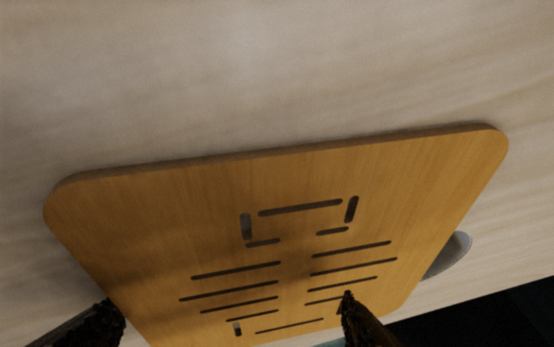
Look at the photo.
- L/R of the point at (518, 206) w.r.t. gripper: Right.
- the point at (463, 195) forward separation from the gripper tips along the gripper's pointing direction: 1.1 centimetres.
- approach-axis distance from the gripper tips to the point at (518, 206): 3.0 centimetres.
- lens-to-point at (542, 232) distance: 15.6 centimetres.
